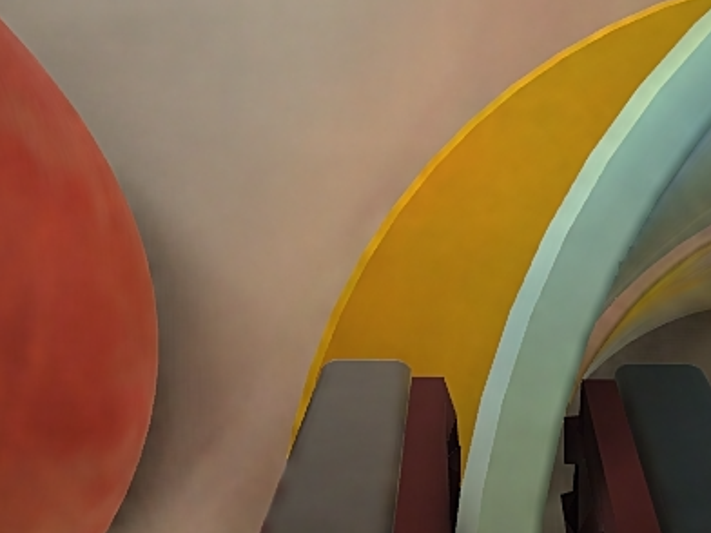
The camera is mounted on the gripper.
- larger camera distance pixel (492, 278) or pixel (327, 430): pixel (492, 278)
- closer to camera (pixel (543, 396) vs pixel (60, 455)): pixel (543, 396)
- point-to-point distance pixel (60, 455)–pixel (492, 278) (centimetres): 5.3
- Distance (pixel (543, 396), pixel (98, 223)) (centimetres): 9.9
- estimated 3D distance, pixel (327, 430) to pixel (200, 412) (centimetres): 12.5
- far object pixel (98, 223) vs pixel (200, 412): pixel (200, 412)
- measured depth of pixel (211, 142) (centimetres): 19.5
